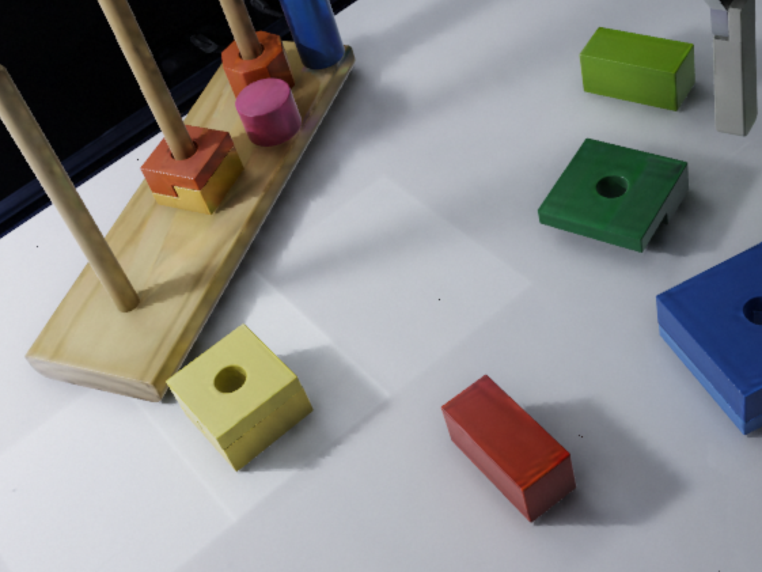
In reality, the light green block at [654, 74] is 3.9 cm wide.
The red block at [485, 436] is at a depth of 52.0 cm.
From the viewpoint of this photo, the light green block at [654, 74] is 65.9 cm away.
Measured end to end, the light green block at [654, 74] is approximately 6.8 cm.
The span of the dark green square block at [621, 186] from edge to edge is 6.4 cm.
